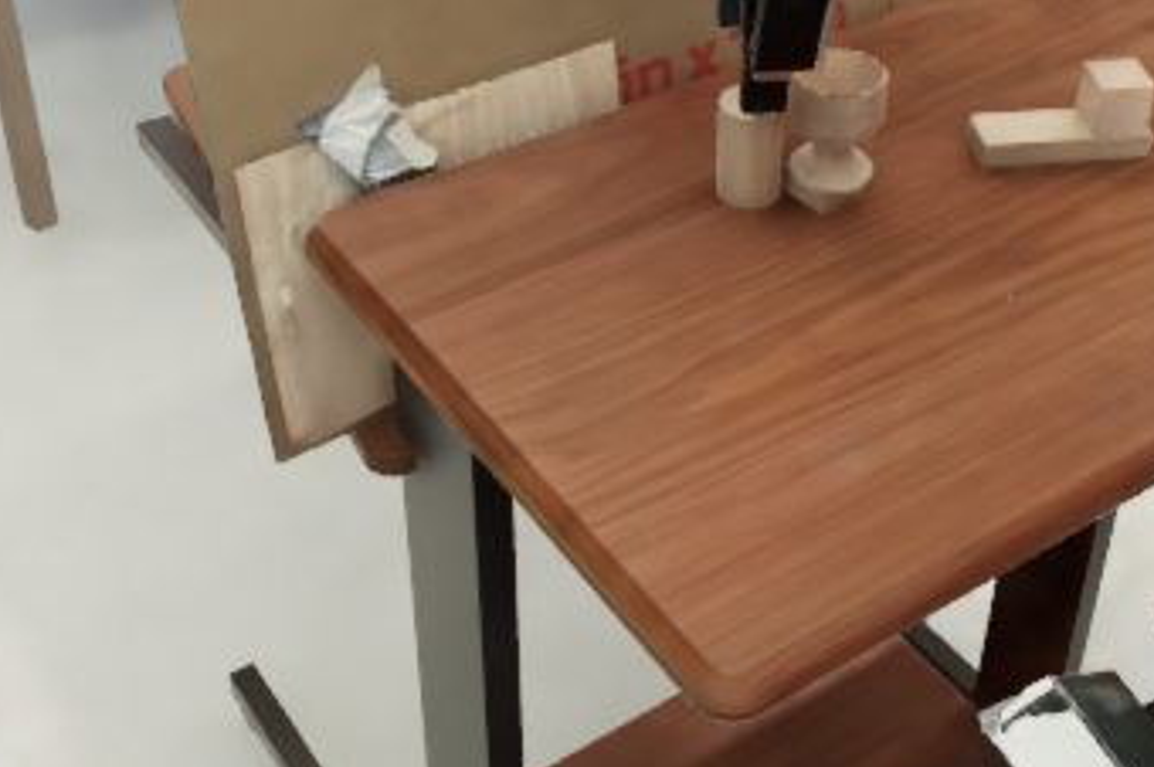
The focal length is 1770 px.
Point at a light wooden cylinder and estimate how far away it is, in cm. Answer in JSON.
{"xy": [758, 181], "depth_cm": 85.7}
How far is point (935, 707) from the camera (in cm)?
148.9
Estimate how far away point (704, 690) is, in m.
0.637
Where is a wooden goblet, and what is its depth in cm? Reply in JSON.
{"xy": [836, 113], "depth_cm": 82.6}
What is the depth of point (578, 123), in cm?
93.1
